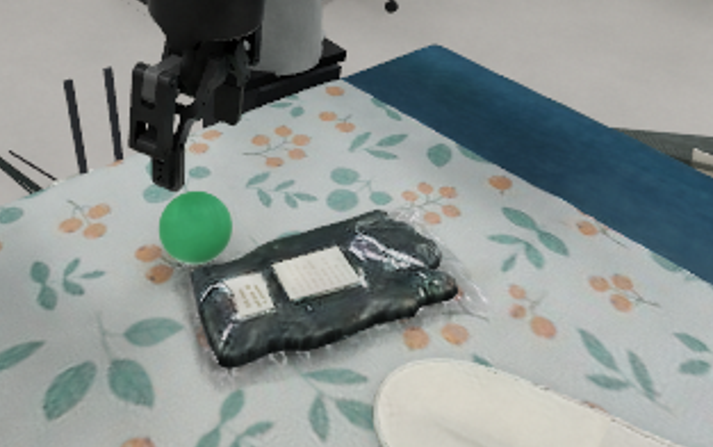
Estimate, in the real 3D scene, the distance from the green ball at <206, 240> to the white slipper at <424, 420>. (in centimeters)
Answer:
Roughly 20.6 centimetres
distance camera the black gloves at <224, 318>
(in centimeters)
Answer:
Roughly 45.7 centimetres
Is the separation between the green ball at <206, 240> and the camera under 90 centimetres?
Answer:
Yes
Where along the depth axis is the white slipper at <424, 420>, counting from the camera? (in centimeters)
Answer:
Roughly 43.7 centimetres
